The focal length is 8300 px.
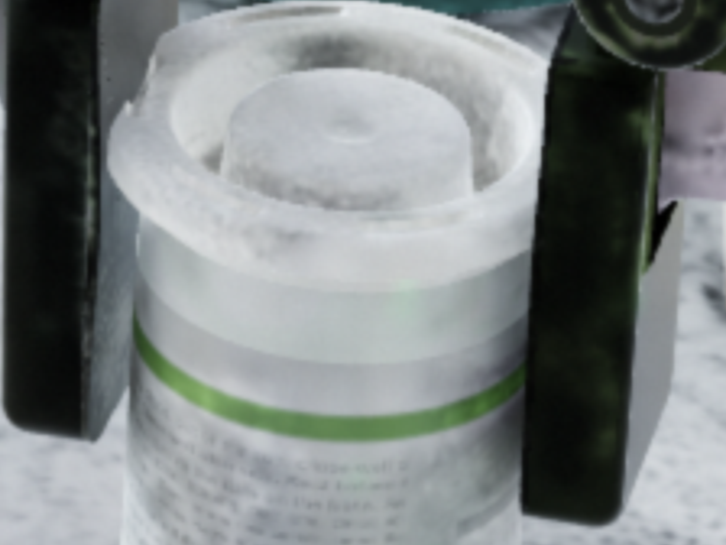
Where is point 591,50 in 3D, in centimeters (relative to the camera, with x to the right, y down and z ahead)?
(1.5, -1.5, 56.2)

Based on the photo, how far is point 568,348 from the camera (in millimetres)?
570

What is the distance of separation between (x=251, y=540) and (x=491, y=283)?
0.083 ft

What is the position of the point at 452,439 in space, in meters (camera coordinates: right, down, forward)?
(0.006, 0.012, 0.577)

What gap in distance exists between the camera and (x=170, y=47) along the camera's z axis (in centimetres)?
58.4

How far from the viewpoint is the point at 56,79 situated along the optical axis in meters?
0.570

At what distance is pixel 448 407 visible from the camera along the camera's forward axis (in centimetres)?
57.5

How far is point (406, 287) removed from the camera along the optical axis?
56.8 cm

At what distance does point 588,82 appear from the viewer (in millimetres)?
560

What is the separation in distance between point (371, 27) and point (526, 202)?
26 millimetres

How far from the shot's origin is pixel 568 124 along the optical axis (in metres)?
0.562

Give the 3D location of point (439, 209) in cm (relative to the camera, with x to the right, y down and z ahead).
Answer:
(0.5, -0.4, 56.7)

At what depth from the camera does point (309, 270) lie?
56.4cm

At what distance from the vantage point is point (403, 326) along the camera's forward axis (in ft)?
1.869
